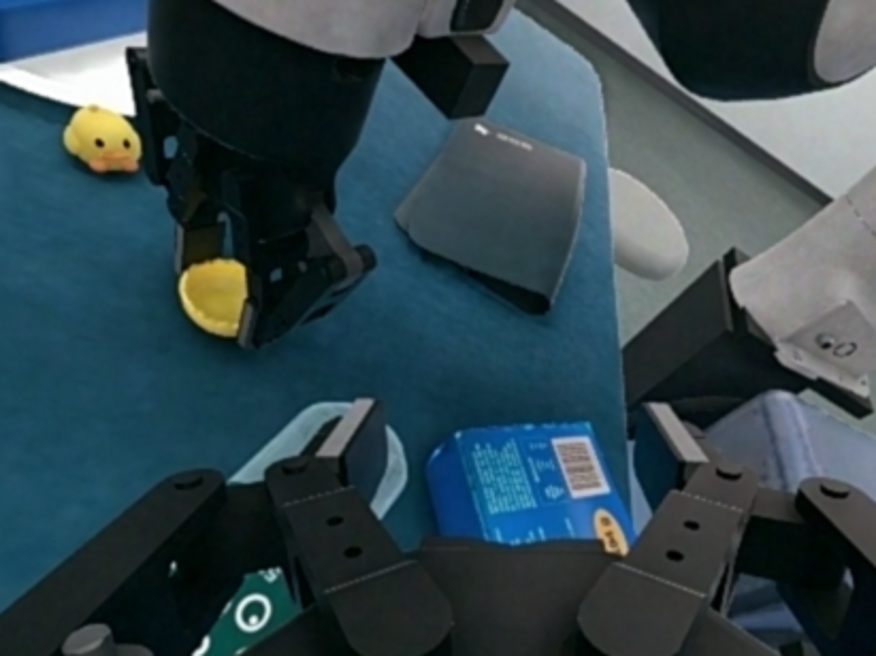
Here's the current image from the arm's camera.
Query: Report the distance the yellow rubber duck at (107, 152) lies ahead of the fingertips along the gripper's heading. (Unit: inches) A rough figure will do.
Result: That'd be 8 inches.
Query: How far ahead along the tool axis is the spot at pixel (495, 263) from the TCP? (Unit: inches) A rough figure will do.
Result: 12 inches more.
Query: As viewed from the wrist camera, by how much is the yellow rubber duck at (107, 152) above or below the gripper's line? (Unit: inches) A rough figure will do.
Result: Estimate: 3 inches up.
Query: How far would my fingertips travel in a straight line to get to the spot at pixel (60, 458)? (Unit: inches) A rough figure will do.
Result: That's about 8 inches.
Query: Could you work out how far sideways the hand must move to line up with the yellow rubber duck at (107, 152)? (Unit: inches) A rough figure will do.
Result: Estimate: 9 inches left.
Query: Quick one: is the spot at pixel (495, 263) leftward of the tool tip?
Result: Yes
